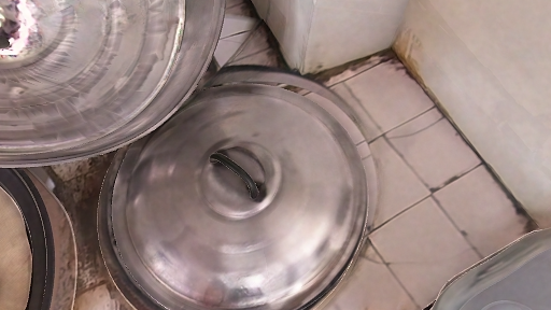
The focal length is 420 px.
| the domed metal lid @ <281, 235> observed depth | 68.4 cm. |
| the surface at <74, 298> observed depth | 70.2 cm. |
| the surface at <191, 284> observed depth | 67.3 cm. |
| the surface at <382, 300> observed depth | 71.1 cm. |
| the surface at <254, 59> observed depth | 90.9 cm. |
| the surface at <72, 40> observed depth | 53.8 cm. |
| estimated 3D distance, the surface at <191, 284> to the domed metal lid @ <281, 235> | 16.1 cm. |
| Distance (the surface at <74, 298>, the surface at <205, 47>) | 45.9 cm. |
